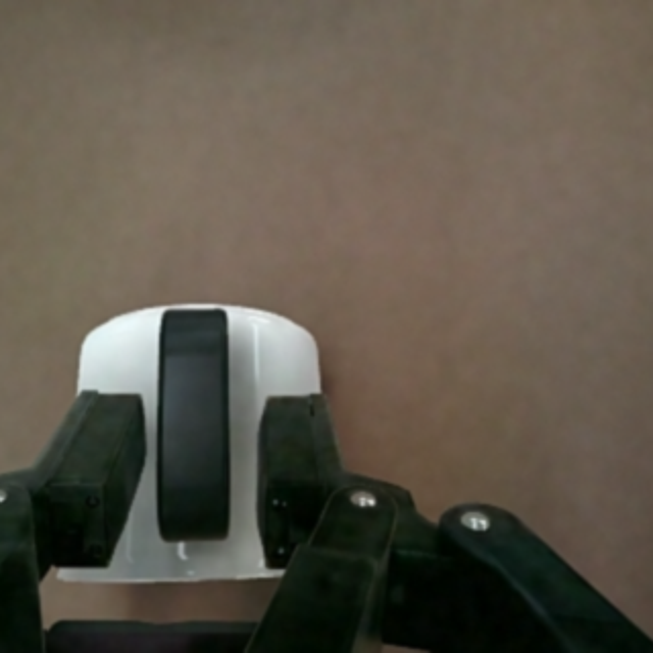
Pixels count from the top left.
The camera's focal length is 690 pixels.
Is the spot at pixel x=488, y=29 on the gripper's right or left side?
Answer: Right.
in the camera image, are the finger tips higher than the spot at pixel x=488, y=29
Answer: No.
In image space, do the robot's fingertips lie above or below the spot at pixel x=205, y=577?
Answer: Above.
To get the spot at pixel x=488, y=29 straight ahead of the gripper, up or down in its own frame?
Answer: Up.
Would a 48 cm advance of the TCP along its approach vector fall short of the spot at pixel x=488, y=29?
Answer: No.
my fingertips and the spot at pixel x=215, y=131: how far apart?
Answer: 182 mm.
